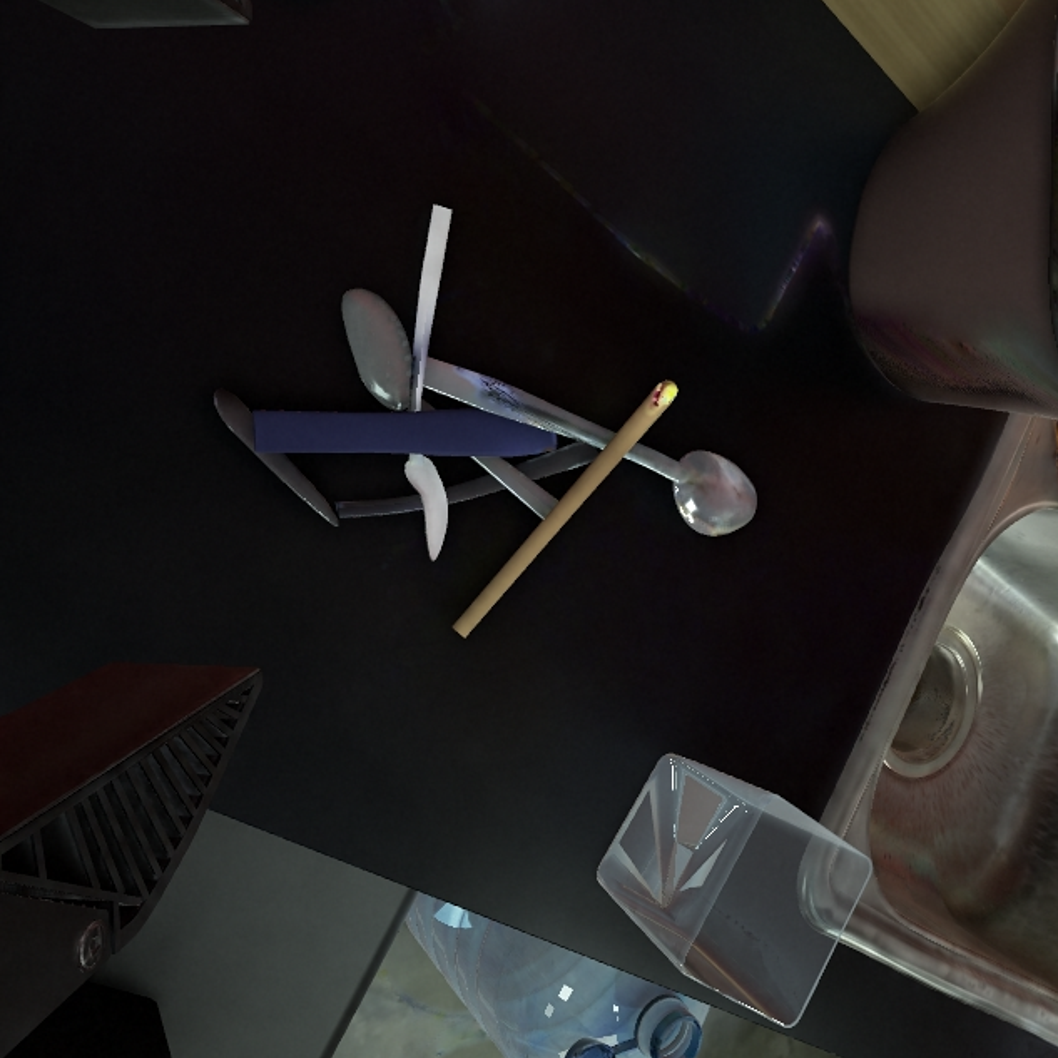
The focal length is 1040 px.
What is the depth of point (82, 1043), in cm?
88.4
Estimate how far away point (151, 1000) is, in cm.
101.5
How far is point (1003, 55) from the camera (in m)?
0.439
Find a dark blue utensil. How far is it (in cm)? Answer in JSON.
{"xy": [274, 437], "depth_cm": 37.2}
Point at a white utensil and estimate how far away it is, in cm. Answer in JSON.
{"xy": [415, 400], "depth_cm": 41.1}
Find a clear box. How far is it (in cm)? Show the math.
Location: (788, 908)
Edge pixels: (621, 827), (837, 941)
Apparent span = √((837 − 621)² + (941 − 827)²) = 244 px
True span ≈ 10.4 cm
Depth = focal length × true span / apparent span = 1040 × 10.4 / 244 = 44.3 cm
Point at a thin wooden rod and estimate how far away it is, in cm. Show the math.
Location: (630, 428)
Edge pixels: (456, 631), (674, 382)
Apparent span = √((674 − 456)² + (631 − 382)²) = 331 px
True span ≈ 13.6 cm
Depth = focal length × true span / apparent span = 1040 × 13.6 / 331 = 42.7 cm
